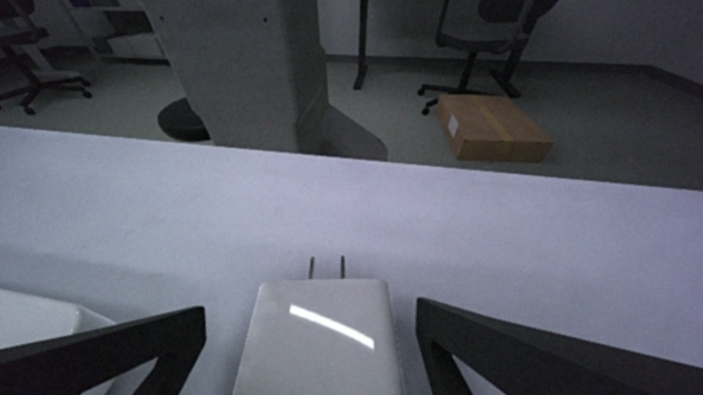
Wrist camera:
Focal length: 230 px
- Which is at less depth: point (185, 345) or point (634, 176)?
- Point (185, 345)
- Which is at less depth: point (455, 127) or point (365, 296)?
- Point (365, 296)
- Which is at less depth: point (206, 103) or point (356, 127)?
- Point (206, 103)
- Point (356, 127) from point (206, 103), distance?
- 45.5 centimetres
